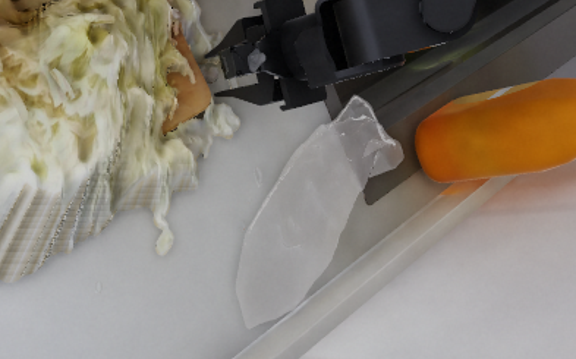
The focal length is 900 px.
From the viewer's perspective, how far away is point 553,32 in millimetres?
1284

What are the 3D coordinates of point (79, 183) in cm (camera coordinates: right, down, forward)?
(-16.4, 0.4, 69.8)

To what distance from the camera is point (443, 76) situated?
121.1cm

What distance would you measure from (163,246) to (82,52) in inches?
9.03

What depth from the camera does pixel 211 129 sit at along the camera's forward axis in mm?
880

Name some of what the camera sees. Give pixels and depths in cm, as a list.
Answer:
- clear plastic bag [295, 220]: 93.5 cm

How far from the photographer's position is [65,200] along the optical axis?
0.700 m

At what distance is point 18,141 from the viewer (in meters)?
0.655

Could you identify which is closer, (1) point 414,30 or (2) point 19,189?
(2) point 19,189

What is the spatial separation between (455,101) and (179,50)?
1.307ft

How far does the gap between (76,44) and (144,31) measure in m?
0.098

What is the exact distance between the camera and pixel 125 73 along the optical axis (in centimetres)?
72.4

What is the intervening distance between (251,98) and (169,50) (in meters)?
0.088

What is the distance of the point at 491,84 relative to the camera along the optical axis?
1180 mm

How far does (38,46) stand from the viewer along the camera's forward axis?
0.661 meters

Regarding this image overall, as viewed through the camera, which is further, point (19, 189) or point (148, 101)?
point (148, 101)

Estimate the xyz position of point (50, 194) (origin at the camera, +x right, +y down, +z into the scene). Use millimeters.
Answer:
(-181, 11, 674)

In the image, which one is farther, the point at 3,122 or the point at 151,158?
the point at 151,158
